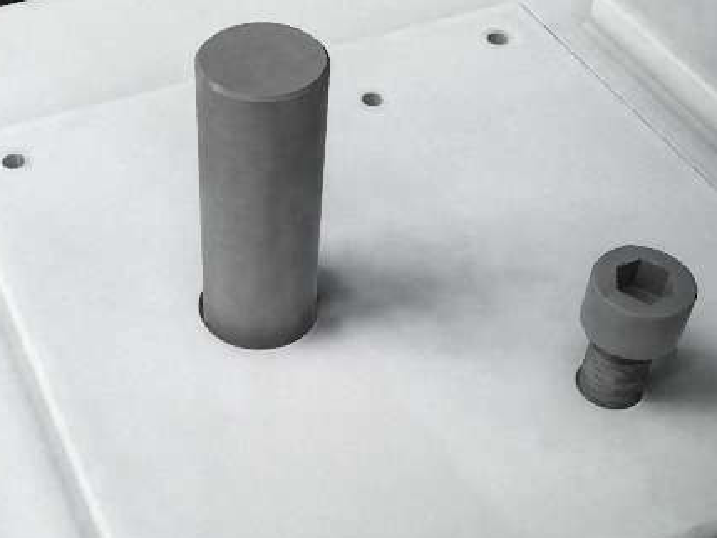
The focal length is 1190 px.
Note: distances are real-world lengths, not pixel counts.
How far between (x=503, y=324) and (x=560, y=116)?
0.167ft

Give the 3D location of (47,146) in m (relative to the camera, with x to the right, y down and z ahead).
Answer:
(-0.051, -0.020, 0.193)

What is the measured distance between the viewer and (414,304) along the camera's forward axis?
0.567 feet

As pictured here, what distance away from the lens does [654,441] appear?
15.8cm

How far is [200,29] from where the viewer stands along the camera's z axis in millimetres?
234

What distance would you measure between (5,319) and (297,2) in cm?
9.9

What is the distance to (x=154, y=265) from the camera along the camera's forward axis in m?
0.175

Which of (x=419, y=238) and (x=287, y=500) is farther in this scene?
(x=419, y=238)

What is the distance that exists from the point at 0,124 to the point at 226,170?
0.081 meters

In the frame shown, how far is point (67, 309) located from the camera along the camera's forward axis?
0.167m

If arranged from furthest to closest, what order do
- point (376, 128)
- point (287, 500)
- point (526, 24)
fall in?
point (526, 24)
point (376, 128)
point (287, 500)

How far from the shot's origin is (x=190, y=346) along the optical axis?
0.164 meters

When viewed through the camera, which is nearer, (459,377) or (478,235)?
(459,377)

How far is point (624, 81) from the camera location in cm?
23.0

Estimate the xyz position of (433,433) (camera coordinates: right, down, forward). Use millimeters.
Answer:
(10, 21, 156)

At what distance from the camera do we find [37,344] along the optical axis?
0.532ft
